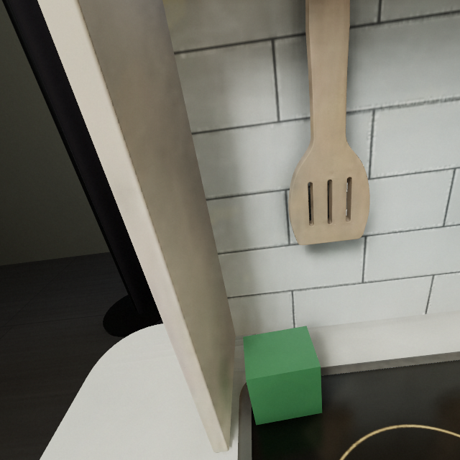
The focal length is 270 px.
which farther the wooden slotted spatula or the green block: green block
the green block width (real) (centimetres): 3.7
est. distance the green block at (274, 354) to the wooden slotted spatula at (324, 67) (centimetres): 13.7
